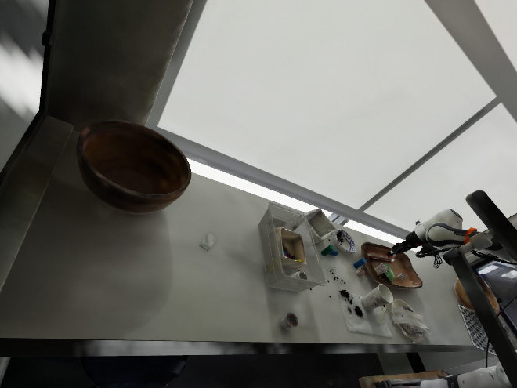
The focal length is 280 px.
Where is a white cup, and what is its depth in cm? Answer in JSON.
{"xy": [377, 299], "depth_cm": 119.3}
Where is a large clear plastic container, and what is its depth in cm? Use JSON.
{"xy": [269, 219], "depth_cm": 107.5}
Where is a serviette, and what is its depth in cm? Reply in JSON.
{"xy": [356, 324], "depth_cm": 115.0}
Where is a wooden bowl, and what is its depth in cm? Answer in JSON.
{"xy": [148, 185], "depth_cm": 91.7}
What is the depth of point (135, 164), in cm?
92.3
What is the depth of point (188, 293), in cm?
80.1
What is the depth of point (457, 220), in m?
1.172
